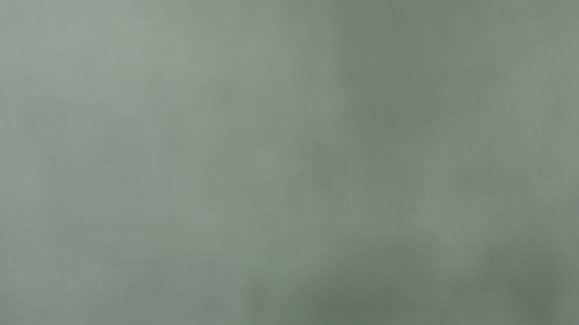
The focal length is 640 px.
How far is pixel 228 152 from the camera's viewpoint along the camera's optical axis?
42mm

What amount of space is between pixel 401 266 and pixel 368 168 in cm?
1.2

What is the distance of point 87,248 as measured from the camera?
4.8cm

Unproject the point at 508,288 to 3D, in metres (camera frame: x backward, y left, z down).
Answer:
(-0.054, -0.018, 0.010)

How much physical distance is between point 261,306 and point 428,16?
0.096ft

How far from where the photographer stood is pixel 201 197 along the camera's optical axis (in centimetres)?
4.5

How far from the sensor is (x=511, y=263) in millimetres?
52

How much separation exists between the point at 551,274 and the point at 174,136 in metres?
0.03

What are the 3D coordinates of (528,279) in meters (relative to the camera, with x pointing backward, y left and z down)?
(-0.054, -0.020, 0.010)

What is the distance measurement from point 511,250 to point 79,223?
3.3 centimetres

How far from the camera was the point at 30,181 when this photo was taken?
43mm

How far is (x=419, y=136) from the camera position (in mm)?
42

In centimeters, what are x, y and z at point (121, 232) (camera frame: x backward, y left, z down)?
(-4.7, 1.2, 0.5)

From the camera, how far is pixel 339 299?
0.178 feet

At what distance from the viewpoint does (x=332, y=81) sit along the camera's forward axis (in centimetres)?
3.9

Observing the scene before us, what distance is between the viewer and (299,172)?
0.144 feet
